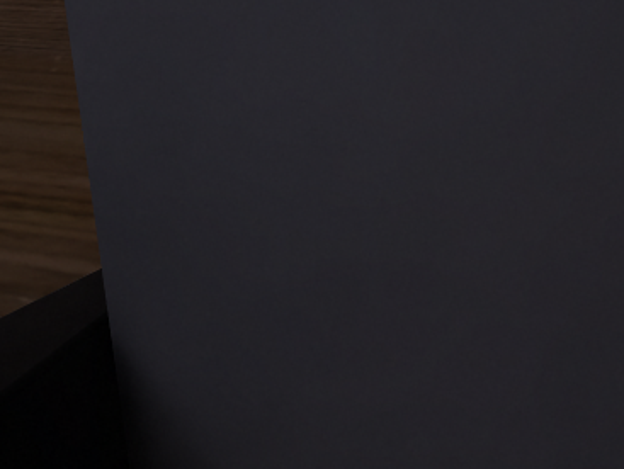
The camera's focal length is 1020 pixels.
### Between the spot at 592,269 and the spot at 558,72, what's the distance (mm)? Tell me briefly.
Straight line: 17 mm.

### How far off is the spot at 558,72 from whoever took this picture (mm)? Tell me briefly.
Around 73 mm.

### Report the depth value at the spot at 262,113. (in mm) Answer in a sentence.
The camera is 77 mm from the spot at 262,113.

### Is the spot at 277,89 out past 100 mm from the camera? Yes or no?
No.

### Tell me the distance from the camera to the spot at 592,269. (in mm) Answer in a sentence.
It's about 80 mm away.

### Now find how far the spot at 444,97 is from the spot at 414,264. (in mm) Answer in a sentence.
They're about 14 mm apart.

